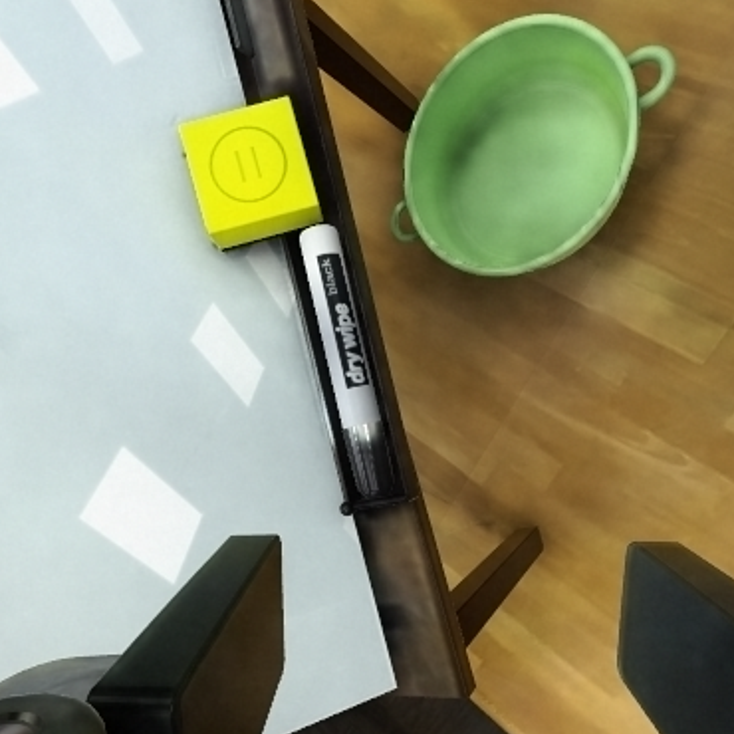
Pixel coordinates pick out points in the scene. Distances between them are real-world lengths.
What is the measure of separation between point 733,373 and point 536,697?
0.295 m

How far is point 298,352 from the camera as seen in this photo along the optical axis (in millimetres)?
251

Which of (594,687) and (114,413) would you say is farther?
(594,687)

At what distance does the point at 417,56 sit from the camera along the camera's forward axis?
1.486 ft

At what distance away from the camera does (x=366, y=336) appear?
0.241 meters

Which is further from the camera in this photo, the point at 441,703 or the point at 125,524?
the point at 441,703

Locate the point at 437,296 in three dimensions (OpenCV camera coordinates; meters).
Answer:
(0.061, -0.054, 0.442)

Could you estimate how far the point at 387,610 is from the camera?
0.241 metres

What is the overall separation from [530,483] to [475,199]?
0.747 feet

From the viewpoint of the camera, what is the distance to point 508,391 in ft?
1.338

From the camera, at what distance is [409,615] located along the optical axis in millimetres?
235

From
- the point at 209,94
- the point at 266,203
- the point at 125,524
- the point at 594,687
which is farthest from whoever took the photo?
the point at 594,687

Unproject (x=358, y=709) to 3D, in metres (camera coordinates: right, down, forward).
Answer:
(-0.022, 0.990, 1.359)

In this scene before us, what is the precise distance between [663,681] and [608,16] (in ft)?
1.424

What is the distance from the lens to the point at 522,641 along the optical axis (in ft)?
1.305

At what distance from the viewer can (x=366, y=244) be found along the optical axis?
18.94 inches

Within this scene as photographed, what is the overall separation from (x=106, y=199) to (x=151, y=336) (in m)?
0.063
